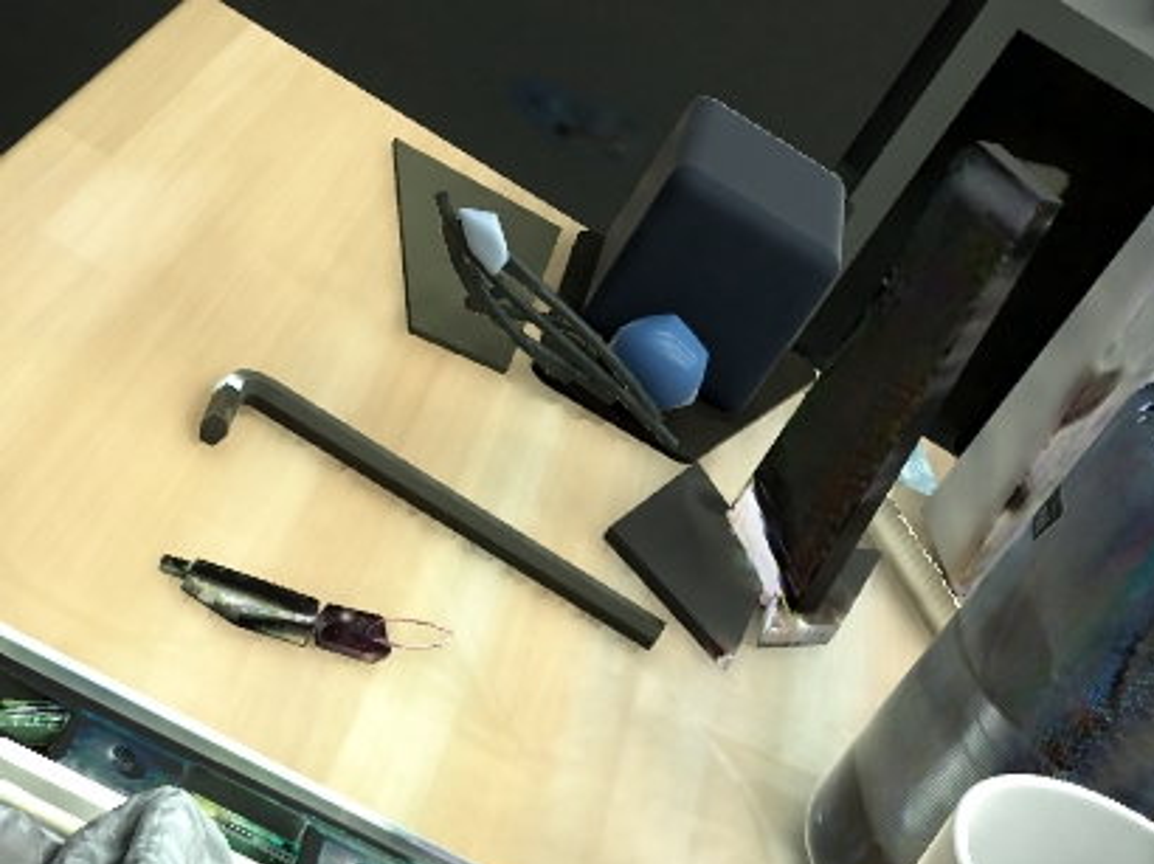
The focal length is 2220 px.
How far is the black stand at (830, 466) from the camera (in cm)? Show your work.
Actual size ≈ 16.7 cm
Opposite edges: (681, 623), (1032, 255)
Apparent size = √((1032 − 681)² + (623 − 255)²) = 509 px
Depth = focal length × actual size ÷ apparent size = 2220 × 16.7 ÷ 509 = 72.8 cm
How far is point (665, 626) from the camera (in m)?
0.738
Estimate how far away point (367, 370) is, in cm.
75.9
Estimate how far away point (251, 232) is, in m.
0.789
